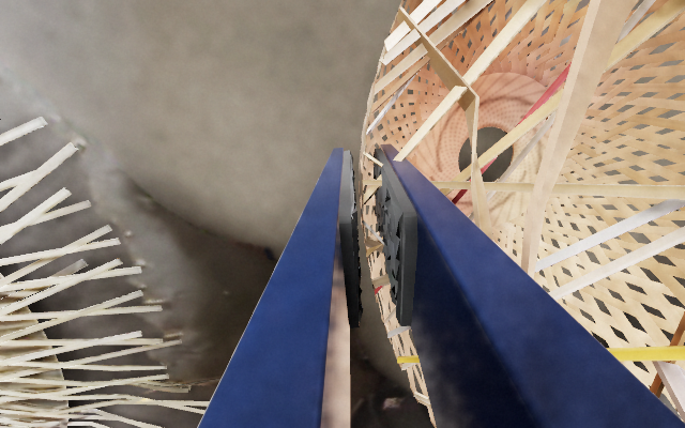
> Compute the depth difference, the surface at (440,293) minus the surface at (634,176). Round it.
-0.12 m.
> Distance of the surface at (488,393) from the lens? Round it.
About 0.02 m from the camera.
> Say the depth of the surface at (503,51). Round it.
I'd estimate 0.14 m.
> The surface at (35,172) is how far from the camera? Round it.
Roughly 0.16 m from the viewpoint.
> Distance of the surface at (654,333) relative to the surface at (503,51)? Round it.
Estimated: 0.17 m.
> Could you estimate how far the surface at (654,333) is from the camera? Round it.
I'd estimate 0.13 m.
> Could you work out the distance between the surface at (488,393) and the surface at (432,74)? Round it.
Around 0.16 m.
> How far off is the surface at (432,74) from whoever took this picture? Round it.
0.14 m.
